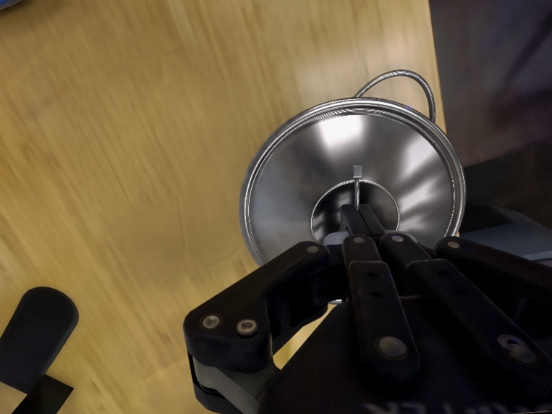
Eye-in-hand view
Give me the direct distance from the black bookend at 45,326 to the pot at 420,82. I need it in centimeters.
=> 36.6
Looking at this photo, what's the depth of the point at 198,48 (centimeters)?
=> 21.4
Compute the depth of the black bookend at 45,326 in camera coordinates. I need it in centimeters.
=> 30.4
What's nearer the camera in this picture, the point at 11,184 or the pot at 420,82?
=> pot at 420,82
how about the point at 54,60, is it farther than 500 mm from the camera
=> No.
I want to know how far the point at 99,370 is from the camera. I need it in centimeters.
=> 32.5
